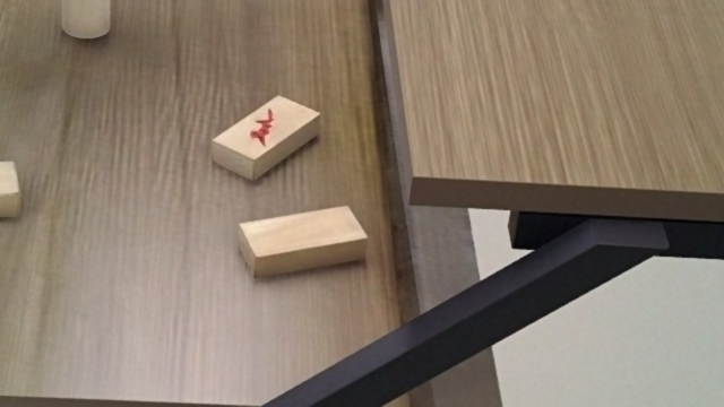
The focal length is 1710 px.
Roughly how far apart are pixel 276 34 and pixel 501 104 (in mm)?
324

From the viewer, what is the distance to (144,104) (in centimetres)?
98.5

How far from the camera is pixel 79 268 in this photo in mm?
857

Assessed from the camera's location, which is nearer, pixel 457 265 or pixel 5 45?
pixel 457 265

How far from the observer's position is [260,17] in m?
1.08

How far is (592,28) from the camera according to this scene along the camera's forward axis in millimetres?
834

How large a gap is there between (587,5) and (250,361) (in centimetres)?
24.4

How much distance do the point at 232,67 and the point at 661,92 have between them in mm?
322

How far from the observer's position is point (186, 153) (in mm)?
949

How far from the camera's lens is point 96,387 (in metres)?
0.79

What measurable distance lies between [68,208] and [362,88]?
212mm

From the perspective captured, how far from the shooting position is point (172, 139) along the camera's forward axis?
959 millimetres

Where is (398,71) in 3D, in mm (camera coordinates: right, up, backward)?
(17, 61, -784)

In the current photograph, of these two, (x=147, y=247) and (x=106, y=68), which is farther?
(x=106, y=68)

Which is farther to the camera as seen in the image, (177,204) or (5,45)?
(5,45)

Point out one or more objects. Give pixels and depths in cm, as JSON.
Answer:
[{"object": "plain wooden block", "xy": [260, 243], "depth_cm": 86.5}]

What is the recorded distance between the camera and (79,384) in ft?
2.58

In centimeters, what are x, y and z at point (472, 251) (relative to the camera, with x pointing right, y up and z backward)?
(5.8, -2.5, -89.9)
